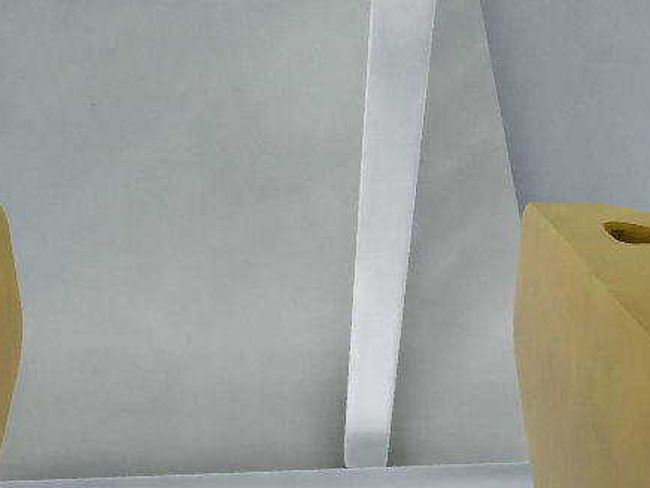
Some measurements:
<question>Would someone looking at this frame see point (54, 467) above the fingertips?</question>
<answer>No.</answer>
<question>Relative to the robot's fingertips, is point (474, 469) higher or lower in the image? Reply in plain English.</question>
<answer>In the image, point (474, 469) appears lower than the robot's fingertips.</answer>
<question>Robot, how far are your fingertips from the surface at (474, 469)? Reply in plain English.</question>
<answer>The separation between the fingertips and the surface at (474, 469) measures 103 mm.</answer>
